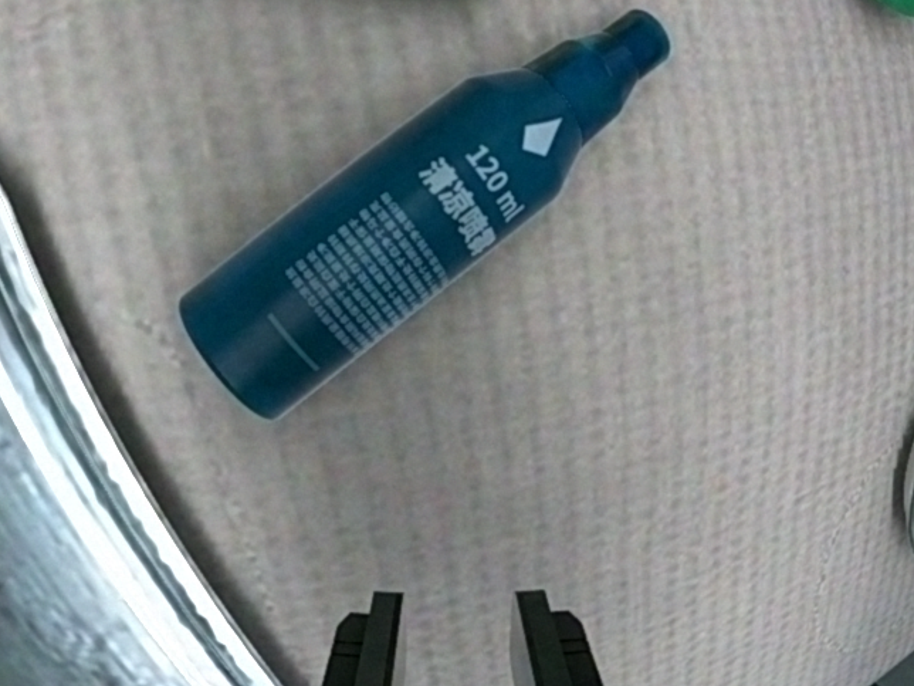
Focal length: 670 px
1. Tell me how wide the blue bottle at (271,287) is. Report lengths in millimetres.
40
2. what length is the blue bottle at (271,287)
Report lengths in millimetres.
111
